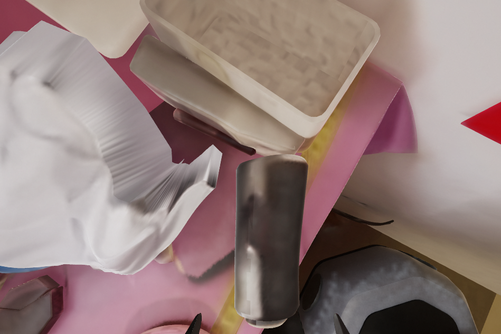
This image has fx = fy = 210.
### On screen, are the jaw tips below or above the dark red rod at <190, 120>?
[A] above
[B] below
B

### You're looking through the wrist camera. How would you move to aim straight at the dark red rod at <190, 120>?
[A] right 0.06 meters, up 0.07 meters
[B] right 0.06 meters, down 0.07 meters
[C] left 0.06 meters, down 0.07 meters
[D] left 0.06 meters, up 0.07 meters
D

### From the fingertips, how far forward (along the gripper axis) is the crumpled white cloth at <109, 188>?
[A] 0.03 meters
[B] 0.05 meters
A

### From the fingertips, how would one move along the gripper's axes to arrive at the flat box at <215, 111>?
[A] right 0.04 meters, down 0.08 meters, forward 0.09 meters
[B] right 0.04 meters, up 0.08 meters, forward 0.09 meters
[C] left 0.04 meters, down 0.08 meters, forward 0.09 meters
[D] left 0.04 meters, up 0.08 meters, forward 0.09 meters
D

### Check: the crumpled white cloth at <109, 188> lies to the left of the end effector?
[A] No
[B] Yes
B

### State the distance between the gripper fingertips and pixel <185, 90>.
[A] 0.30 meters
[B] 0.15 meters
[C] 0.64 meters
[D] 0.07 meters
B

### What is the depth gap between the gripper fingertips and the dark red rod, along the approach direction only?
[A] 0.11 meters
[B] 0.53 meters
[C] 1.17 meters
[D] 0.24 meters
A

